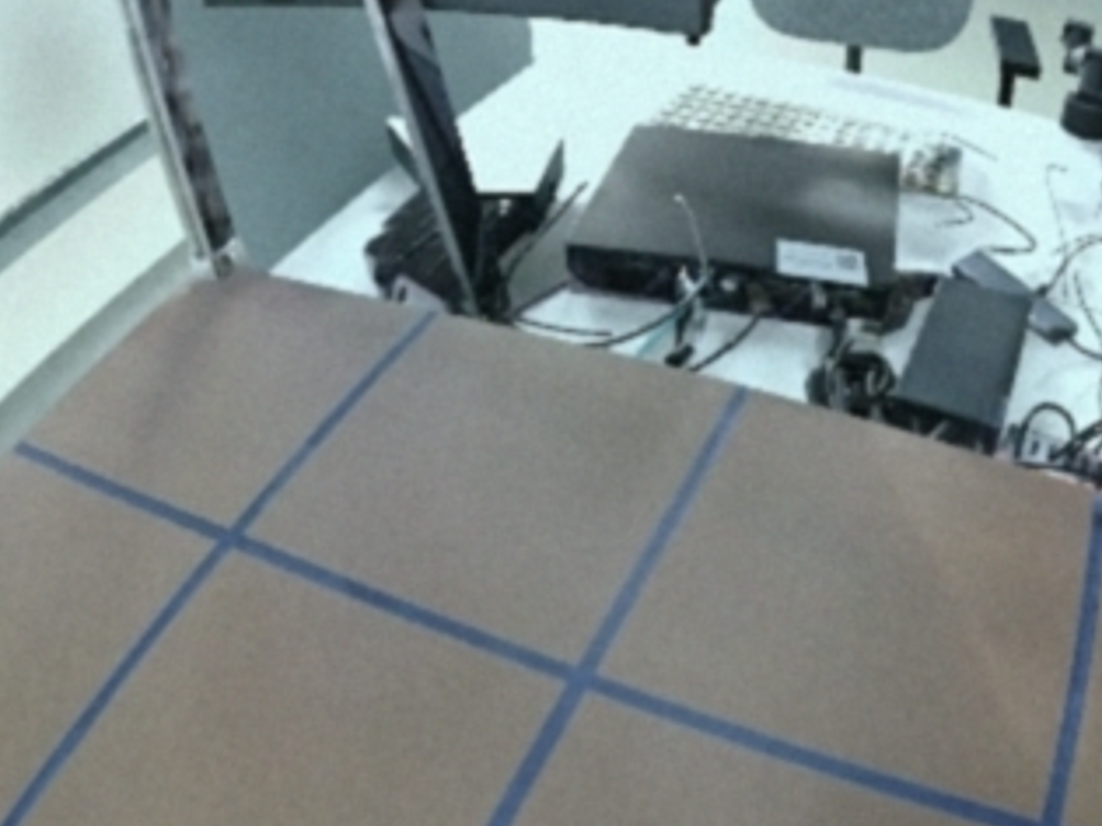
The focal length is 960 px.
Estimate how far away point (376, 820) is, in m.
0.421
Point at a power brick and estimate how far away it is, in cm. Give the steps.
Pixel: (974, 327)
Endpoints: (910, 347), (1014, 379)
Apparent size = sqrt((1014 - 910)^2 + (379 - 347)^2) = 109 px
Real size ≈ 8.5 cm
Distance = focal length * real size / apparent size = 960 * 8.5 / 109 = 74.9 cm
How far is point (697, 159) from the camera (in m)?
0.888
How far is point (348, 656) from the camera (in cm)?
48.2
